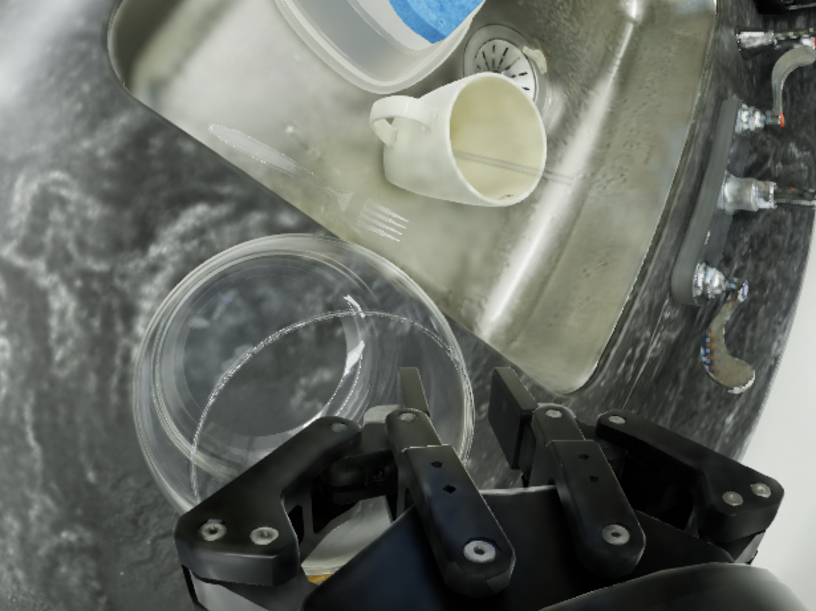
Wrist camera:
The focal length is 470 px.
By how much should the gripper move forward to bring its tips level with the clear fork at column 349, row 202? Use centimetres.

22.4

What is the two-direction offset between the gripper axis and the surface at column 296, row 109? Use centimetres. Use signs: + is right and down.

(-8.9, -13.6)

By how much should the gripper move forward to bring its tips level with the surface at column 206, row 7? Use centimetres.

17.5

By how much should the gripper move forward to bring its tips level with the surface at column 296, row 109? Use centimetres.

21.1

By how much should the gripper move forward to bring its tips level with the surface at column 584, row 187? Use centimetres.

30.4

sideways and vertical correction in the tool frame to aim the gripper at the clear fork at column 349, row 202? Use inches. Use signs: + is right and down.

(-1.9, -2.4)

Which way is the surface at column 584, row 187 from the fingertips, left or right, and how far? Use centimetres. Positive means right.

+19.2

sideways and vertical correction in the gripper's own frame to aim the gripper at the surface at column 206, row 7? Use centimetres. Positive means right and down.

(-15.3, -21.7)

